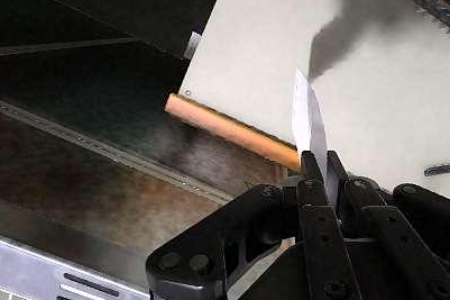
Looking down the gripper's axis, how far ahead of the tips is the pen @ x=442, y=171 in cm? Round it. 30
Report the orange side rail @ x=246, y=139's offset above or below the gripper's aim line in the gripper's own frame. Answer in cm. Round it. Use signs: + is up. -10
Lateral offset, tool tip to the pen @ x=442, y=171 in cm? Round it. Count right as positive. 27
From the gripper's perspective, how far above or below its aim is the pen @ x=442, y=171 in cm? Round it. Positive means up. -16
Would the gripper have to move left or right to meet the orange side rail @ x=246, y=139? left
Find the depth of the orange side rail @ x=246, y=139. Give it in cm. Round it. 49
